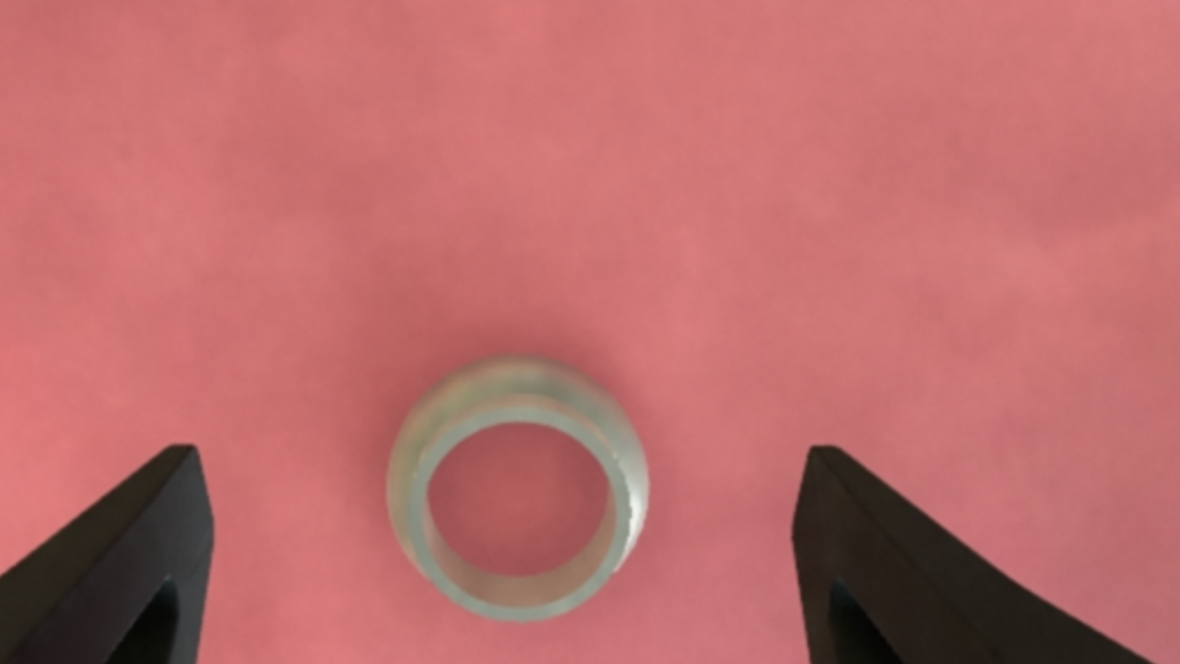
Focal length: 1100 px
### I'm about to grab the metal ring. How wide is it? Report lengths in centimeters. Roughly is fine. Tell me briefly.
About 4 centimeters.

